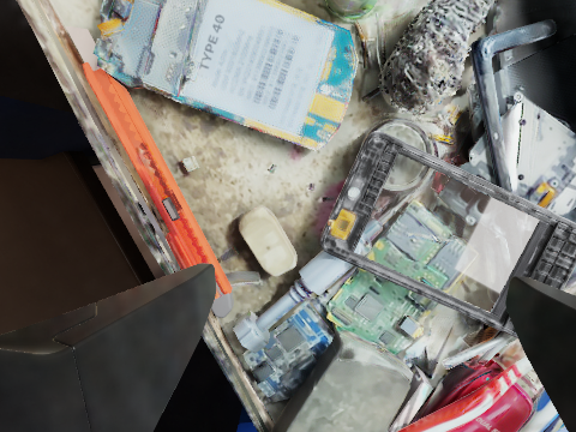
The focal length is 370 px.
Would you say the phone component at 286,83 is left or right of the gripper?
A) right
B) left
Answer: B
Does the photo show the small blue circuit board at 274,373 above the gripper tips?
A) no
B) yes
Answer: A
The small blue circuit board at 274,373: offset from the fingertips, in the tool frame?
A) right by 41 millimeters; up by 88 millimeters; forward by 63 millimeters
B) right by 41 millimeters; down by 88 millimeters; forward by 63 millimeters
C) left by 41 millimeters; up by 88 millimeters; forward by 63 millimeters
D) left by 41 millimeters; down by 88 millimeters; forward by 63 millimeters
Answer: D
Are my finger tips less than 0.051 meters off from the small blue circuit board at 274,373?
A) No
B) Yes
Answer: A
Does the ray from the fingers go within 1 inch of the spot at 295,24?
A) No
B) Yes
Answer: A
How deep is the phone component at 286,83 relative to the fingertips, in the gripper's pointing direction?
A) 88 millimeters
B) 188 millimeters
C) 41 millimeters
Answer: A
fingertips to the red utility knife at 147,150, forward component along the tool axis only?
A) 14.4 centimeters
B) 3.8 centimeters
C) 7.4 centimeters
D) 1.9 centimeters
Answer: C
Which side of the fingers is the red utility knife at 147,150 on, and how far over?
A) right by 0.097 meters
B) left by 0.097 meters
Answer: B
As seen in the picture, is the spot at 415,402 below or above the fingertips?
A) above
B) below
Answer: B
